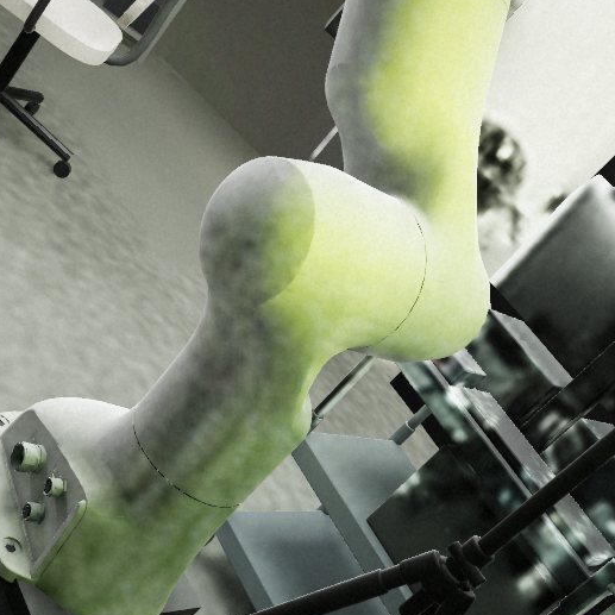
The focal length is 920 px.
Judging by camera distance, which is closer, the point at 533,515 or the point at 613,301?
the point at 533,515

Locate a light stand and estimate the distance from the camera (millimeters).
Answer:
[437, 576], 953 millimeters

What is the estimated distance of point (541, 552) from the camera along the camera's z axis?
157.4 cm

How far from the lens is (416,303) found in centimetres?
60.0

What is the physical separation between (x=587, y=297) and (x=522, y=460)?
37.0 cm

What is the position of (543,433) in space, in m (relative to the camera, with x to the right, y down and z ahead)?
(0.461, 0.247, 1.781)

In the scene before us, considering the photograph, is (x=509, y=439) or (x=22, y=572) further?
(x=509, y=439)

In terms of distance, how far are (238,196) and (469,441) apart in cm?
124.8

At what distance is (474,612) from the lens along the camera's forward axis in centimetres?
165.5

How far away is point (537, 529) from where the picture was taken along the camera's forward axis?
158.6 centimetres

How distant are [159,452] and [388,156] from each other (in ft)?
0.858

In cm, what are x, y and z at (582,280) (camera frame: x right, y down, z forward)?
(54.8, -5.4, 182.5)

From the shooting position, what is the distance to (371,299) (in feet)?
1.855

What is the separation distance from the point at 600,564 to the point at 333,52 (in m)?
1.249

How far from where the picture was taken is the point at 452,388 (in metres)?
1.779

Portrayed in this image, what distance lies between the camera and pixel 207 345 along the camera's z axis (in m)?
0.615

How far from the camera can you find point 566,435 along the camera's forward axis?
174.1 cm
